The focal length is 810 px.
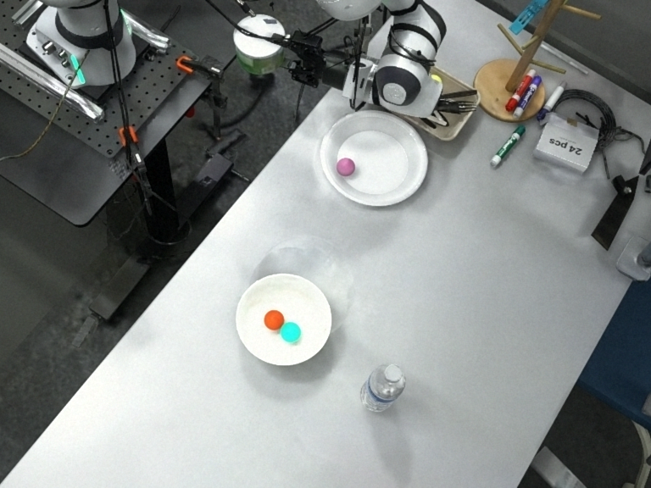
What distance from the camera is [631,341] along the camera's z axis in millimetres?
1942

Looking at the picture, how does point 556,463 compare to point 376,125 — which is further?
point 376,125

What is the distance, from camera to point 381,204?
5.469 ft

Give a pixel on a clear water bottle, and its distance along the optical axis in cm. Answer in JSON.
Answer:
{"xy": [378, 397], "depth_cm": 141.3}

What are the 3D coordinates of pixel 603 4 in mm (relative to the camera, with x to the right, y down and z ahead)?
(834, -717, 2431)

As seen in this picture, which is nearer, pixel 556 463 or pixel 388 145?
pixel 556 463

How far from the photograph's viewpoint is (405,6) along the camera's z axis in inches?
58.10

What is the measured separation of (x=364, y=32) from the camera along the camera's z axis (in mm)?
1526

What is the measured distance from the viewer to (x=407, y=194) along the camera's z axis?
1.682 m

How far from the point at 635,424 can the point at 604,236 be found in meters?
0.542

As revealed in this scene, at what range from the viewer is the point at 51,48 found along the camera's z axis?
1.584 metres

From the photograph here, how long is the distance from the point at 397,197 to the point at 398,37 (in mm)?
336

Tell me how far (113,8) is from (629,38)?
1658 mm

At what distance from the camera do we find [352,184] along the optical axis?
170.7 cm

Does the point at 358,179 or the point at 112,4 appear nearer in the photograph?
the point at 112,4

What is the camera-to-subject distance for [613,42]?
8.277ft

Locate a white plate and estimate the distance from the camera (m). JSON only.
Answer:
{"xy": [391, 179], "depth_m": 1.721}

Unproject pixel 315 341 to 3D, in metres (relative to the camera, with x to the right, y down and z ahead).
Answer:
(-0.019, 0.185, 1.537)

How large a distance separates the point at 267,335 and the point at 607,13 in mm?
1577

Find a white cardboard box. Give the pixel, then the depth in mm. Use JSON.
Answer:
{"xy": [573, 155], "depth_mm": 1754}
